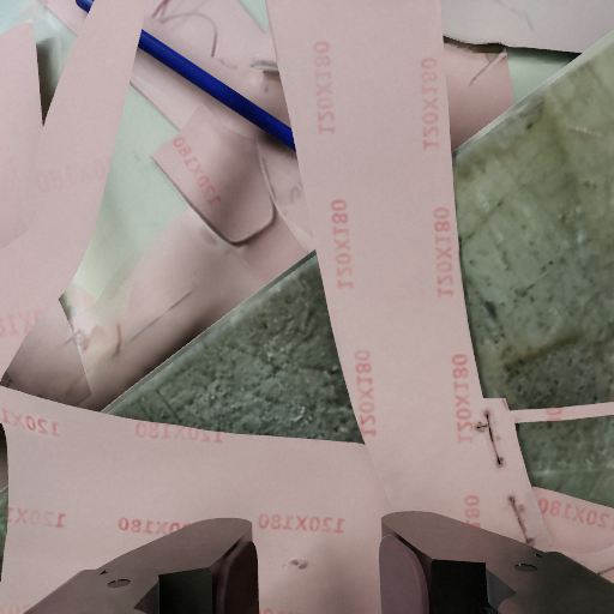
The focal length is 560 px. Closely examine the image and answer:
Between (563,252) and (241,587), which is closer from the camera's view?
(241,587)

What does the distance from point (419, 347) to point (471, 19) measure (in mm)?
152

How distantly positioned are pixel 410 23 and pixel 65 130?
0.13 m

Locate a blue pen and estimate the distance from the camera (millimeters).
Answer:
(274, 124), 244 millimeters

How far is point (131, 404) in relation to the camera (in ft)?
0.70

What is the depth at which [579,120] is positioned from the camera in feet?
0.67

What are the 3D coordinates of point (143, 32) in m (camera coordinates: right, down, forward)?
(-0.071, -0.119, 0.242)

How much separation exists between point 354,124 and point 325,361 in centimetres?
8.8

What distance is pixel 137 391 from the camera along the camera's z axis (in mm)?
215

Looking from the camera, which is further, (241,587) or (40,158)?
(40,158)

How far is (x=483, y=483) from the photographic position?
209 mm

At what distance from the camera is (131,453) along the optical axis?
8.23 inches

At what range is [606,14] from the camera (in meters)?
0.25

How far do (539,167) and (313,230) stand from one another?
0.284ft

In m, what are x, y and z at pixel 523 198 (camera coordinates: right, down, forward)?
(0.080, -0.040, 0.206)

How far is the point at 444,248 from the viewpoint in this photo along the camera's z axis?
20.5 cm

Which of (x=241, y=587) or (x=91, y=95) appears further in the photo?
(x=91, y=95)

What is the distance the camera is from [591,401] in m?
0.21
